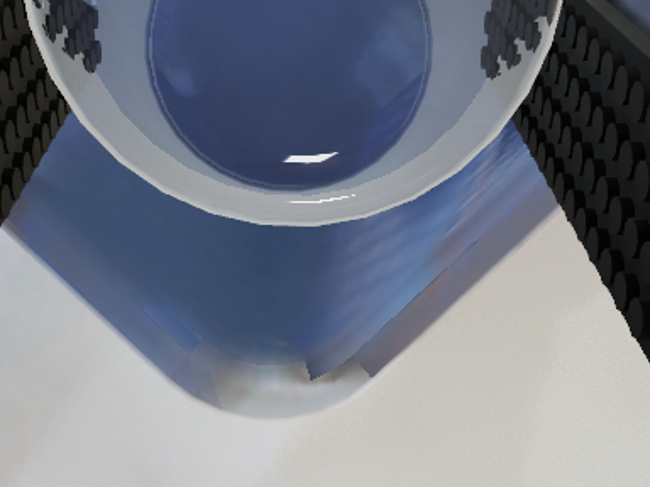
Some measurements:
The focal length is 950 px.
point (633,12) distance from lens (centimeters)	8.2
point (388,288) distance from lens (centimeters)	24.9
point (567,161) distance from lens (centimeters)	9.4
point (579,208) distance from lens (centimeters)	8.6
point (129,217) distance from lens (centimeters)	26.2
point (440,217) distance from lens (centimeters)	25.7
